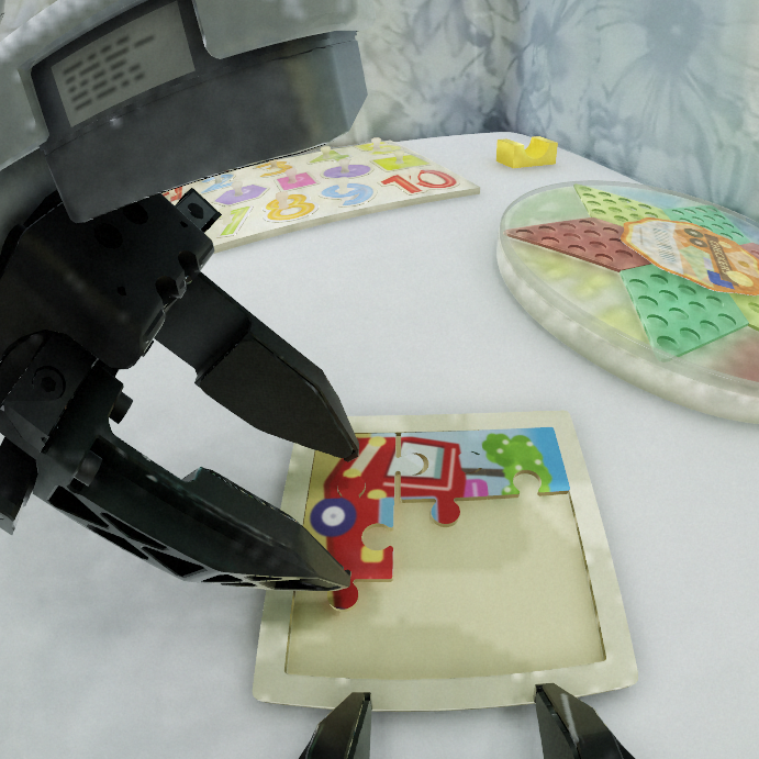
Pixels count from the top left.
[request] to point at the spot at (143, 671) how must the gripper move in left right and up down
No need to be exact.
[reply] 10 cm left and 2 cm down, then it's aligned.
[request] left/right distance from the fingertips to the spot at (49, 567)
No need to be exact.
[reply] Around 15 cm left.
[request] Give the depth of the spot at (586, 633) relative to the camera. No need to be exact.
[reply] Roughly 12 cm.
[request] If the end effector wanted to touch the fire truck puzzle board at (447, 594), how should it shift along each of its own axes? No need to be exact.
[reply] It's 0 cm left, 1 cm up and 4 cm forward.
